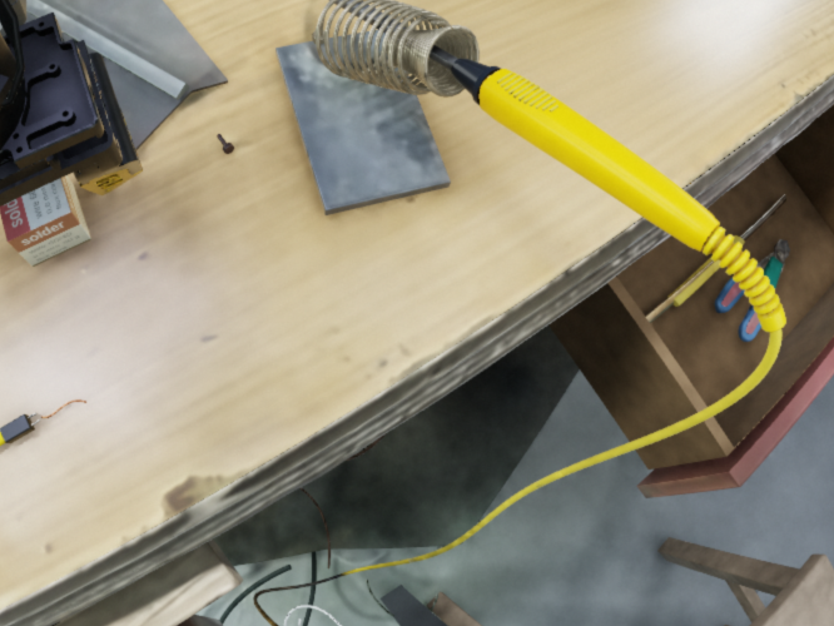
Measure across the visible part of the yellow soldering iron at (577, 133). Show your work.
Real size: about 1.9 cm
Edges: (559, 161), (587, 119)
Size in pixels = sqrt((587 - 559)^2 + (161 - 119)^2) = 50 px
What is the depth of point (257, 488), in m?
0.28
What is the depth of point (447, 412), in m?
1.09
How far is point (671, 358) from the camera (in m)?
0.46
